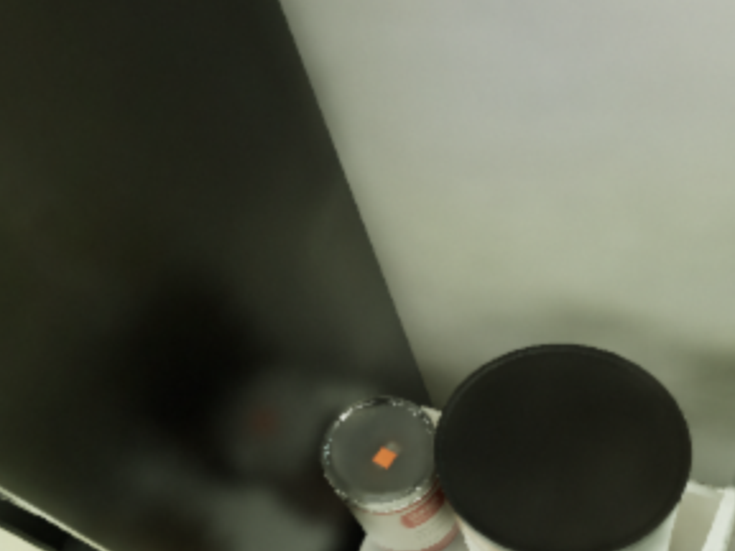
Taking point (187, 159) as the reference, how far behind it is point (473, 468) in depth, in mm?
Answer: Depth difference is 145 millimeters.
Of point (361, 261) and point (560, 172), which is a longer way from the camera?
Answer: Point (361, 261) is deeper.
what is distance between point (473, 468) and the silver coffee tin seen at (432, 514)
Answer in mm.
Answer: Close to 92 millimeters.
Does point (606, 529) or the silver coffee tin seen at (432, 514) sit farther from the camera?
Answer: Farther: the silver coffee tin seen at (432, 514)
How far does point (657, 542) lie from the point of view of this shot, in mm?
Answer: Close to 551 millimeters.
